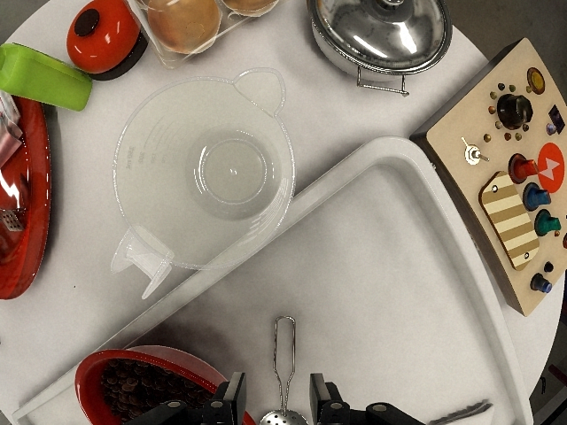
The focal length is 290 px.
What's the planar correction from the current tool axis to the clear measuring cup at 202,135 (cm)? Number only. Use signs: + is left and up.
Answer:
[+5.2, +15.7]
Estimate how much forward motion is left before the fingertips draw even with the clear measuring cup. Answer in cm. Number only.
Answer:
1.9
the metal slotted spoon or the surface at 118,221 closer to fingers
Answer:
metal slotted spoon
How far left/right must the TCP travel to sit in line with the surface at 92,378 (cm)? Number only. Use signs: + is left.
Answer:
+15.6
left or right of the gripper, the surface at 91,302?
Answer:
left
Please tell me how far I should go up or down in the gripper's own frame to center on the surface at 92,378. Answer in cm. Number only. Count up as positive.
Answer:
-3.3
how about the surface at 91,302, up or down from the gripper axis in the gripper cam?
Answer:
up
